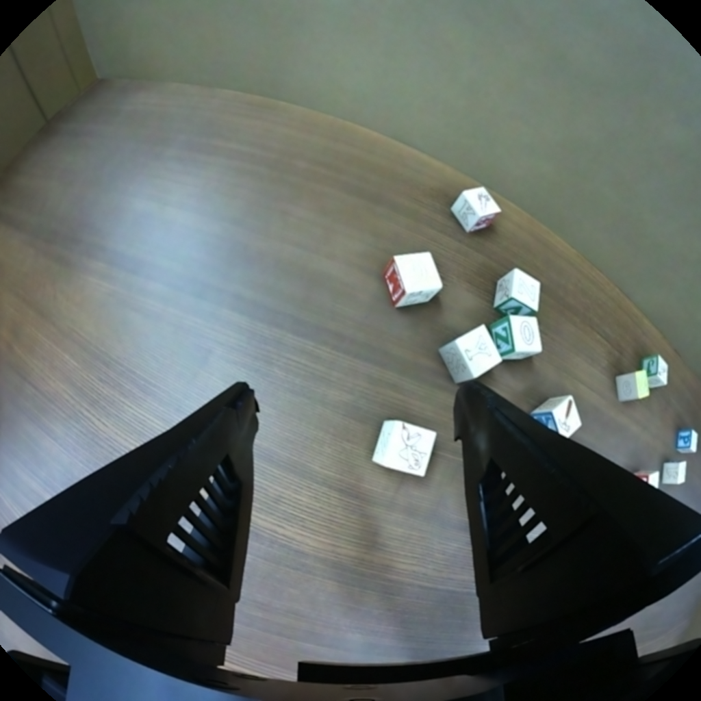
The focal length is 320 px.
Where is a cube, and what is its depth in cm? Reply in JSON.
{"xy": [469, 363], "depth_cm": 20.9}
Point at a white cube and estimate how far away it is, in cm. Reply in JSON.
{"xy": [411, 270], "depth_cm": 21.7}
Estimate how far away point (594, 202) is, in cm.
23.9
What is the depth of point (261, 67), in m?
0.240
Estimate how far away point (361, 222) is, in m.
0.256
